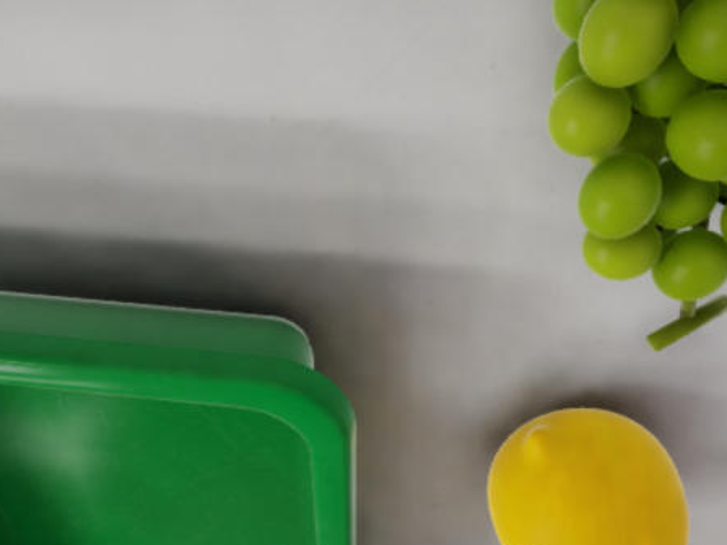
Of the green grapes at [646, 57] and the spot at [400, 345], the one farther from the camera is the spot at [400, 345].
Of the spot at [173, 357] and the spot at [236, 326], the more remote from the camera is the spot at [236, 326].
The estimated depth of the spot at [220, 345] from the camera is 0.204 m.
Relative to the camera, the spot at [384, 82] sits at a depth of 0.179 m.
